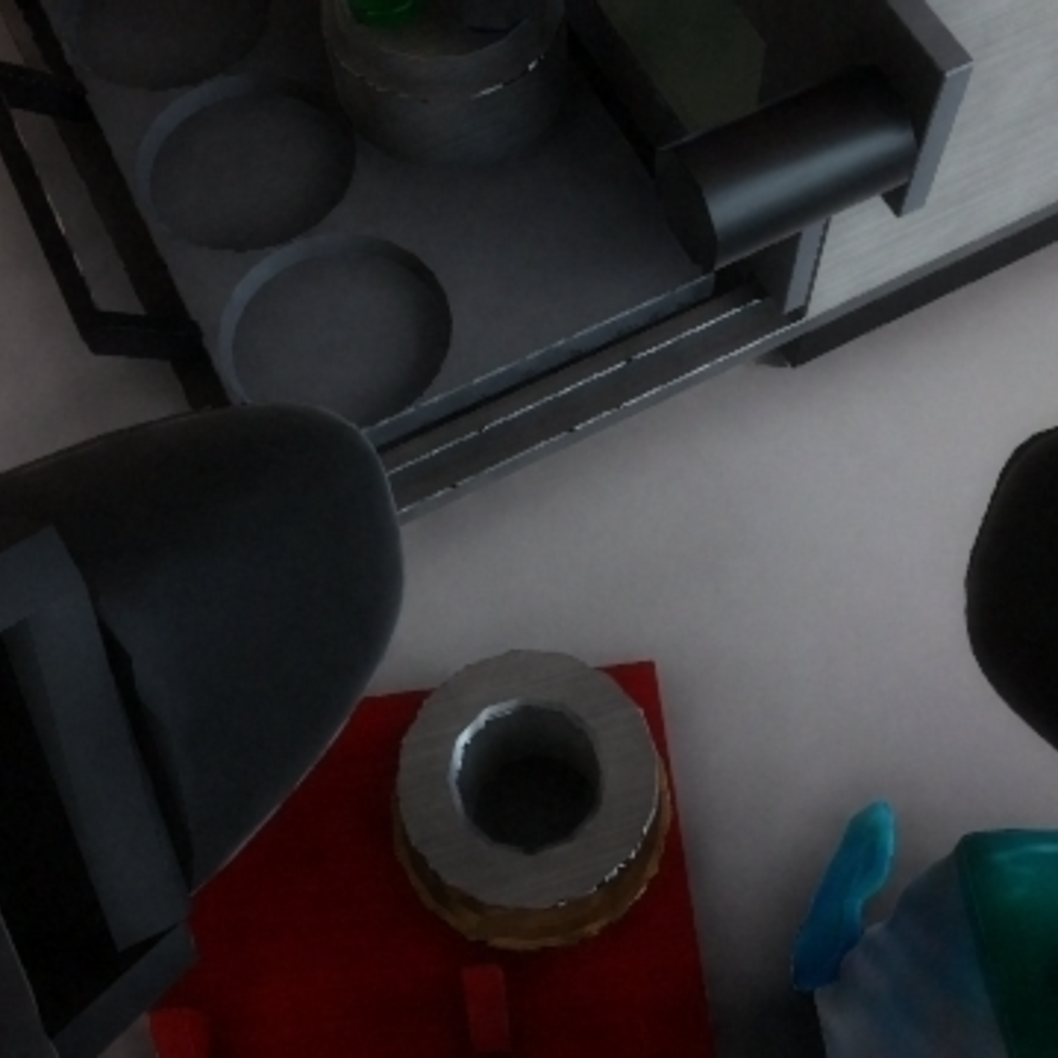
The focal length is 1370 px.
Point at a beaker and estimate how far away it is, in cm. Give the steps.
Pixel: (571, 747)
Edges: (397, 780), (657, 780)
Apparent span = 657 - 397 = 260 px
Physical span ≈ 4.0 cm
Depth = focal length · physical span / apparent span = 1370 · 4.0 / 260 = 21.1 cm
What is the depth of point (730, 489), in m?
0.279
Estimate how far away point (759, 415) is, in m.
0.286
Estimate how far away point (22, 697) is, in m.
0.065
